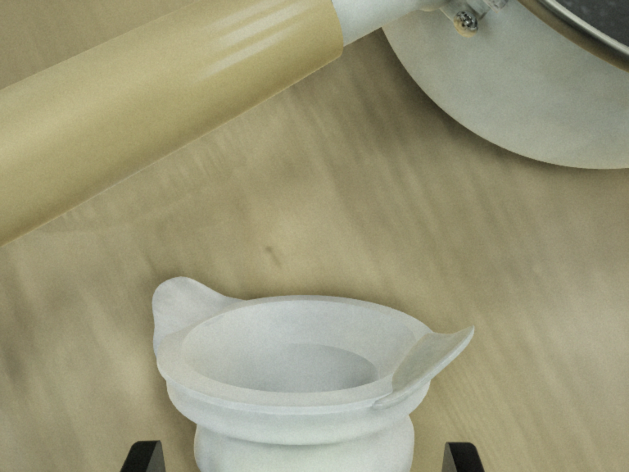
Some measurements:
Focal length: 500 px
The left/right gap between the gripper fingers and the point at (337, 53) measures 8 mm right.
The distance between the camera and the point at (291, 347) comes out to 161 mm.
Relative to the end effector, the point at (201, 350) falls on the left.
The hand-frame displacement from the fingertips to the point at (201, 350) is 29 mm left, 22 mm up and 12 mm forward.
